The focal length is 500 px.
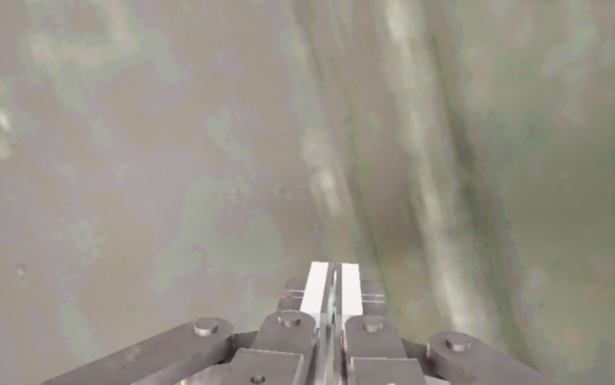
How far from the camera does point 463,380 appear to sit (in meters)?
0.098

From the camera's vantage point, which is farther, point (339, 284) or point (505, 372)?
point (339, 284)

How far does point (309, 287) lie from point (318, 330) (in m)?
0.017

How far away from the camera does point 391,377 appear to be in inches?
3.39

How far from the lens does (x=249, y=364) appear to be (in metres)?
0.089

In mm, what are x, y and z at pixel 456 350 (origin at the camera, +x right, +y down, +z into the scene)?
(31, 33, 104)

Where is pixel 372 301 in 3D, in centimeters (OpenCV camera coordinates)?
(1.8, 3.0, 13.8)

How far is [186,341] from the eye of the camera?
4.16 inches

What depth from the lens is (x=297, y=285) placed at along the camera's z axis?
0.147m

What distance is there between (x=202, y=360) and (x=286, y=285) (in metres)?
0.046

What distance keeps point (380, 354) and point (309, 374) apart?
2.0 cm

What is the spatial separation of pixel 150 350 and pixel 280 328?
2.8 cm

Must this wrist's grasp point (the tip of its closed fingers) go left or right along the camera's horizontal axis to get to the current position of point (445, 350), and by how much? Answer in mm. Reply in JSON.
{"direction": "right", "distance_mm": 21}

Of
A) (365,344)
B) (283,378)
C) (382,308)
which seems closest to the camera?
(283,378)

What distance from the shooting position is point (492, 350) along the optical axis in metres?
0.104

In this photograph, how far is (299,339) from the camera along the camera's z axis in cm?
10.7

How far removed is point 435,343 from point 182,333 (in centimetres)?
5.5

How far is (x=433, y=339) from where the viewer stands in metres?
0.108

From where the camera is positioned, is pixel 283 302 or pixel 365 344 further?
pixel 283 302

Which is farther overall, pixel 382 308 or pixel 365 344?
pixel 382 308

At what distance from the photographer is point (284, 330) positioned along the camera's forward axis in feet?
0.364

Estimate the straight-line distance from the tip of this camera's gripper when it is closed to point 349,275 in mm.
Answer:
13

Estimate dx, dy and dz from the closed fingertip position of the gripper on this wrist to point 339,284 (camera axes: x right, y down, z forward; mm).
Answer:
(1, -8, -15)

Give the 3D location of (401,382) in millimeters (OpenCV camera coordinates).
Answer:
(16, 32, 85)

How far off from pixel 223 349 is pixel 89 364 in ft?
0.086

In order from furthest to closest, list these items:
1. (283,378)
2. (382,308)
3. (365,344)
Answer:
(382,308), (365,344), (283,378)
